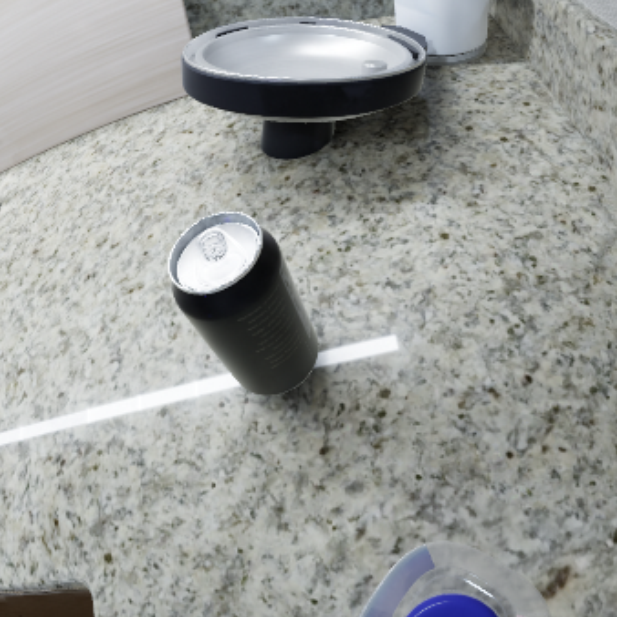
**Question:** whats closer to the camera the cutting board located at <73, 15> or the soda can located at <258, 351>
**Answer:** The soda can.

**Question:** How far does the point at <198, 387> lie from the point of view of this shot?
**Answer:** About 38.1 centimetres.

**Question:** How far back from the lens is the point at <42, 37>?
**Answer:** About 56.2 centimetres.

**Question:** What distance separates the point at <568, 210> from the camera?
**Answer:** About 39.1 centimetres.

**Question:** In this image, which is closer: the point at <400, 130> or the point at <17, 94>?
**Answer:** The point at <400, 130>.

